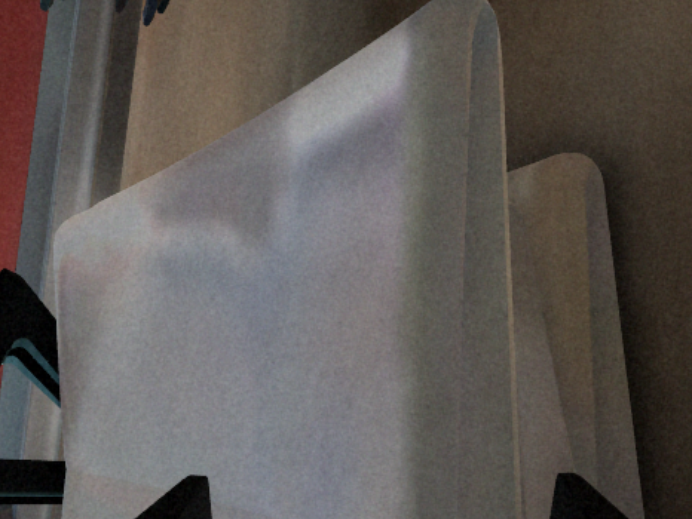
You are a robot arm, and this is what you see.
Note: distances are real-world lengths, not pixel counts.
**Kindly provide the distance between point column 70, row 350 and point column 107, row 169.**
525 millimetres

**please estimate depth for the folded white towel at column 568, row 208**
129 millimetres

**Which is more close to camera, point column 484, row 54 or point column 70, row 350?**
Point column 484, row 54

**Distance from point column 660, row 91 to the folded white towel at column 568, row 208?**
26 millimetres

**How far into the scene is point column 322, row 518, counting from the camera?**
113 millimetres

